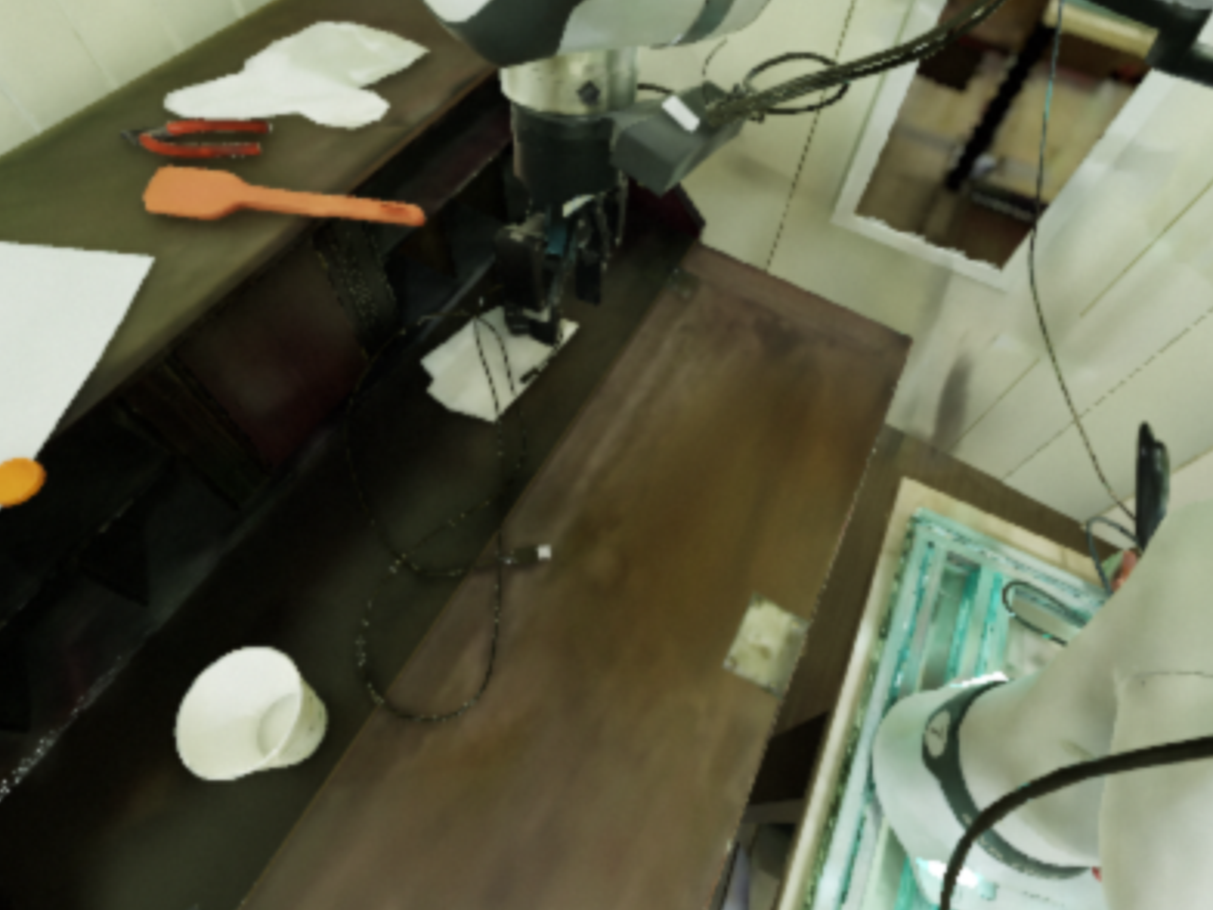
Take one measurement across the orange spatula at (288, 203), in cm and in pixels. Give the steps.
True size ~ 23.3 cm
Edge pixels: (148, 188), (423, 218)
Apparent size = sqrt((423 - 148)**2 + (218 - 188)**2) = 277 px
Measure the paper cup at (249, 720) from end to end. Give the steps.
True size ~ 9.2 cm
Edge pixels: (233, 653), (261, 770)
Apparent size = sqrt((261 - 233)**2 + (770 - 653)**2) = 120 px
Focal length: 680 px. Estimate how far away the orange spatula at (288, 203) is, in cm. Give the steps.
Depth = focal length * true size / apparent size = 680 * 23.3 / 277 = 57.2 cm
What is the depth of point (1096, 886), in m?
0.49
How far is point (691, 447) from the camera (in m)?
0.81
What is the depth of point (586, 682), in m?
0.65
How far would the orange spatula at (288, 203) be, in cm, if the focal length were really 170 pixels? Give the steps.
Depth = focal length * true size / apparent size = 170 * 23.3 / 277 = 14.3 cm
